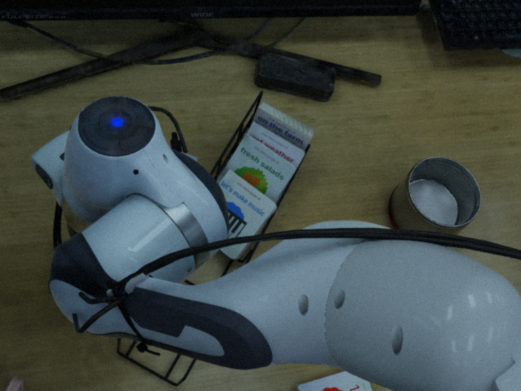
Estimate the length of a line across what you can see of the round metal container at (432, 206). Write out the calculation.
True size ≈ 12.8 cm
Edge pixels: (393, 190), (480, 199)
Apparent size = sqrt((480 - 393)^2 + (199 - 190)^2) = 87 px
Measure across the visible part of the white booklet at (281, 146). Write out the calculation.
True size ≈ 9.0 cm
Edge pixels: (251, 124), (301, 161)
Apparent size = sqrt((301 - 251)^2 + (161 - 124)^2) = 62 px
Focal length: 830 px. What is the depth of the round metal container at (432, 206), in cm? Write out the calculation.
Distance from the camera = focal length * true size / apparent size = 830 * 12.8 / 87 = 122.1 cm
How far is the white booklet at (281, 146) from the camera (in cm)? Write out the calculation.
Distance from the camera = focal length * true size / apparent size = 830 * 9.0 / 62 = 120.5 cm
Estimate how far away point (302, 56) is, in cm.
134.5
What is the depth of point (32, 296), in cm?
109.8
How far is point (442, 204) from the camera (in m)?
1.270
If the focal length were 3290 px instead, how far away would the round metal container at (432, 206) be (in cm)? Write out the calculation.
Distance from the camera = focal length * true size / apparent size = 3290 * 12.8 / 87 = 484.0 cm
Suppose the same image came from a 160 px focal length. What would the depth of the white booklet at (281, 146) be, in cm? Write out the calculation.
Distance from the camera = focal length * true size / apparent size = 160 * 9.0 / 62 = 23.2 cm
